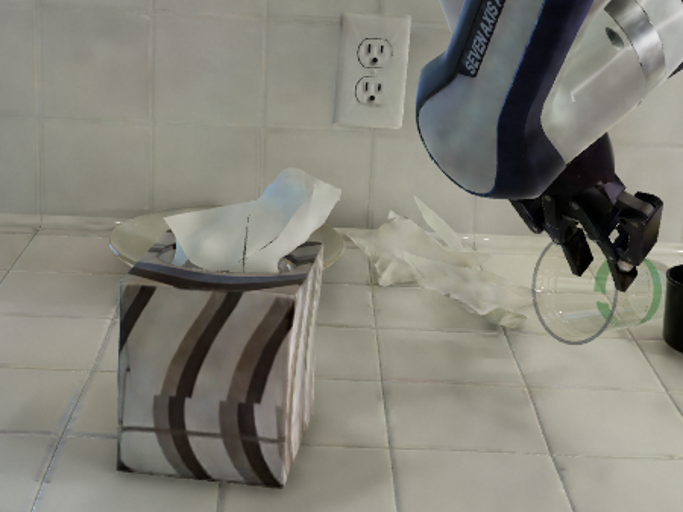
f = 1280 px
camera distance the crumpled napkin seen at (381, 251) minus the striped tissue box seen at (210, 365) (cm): 42
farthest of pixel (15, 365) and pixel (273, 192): pixel (15, 365)
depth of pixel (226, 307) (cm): 79
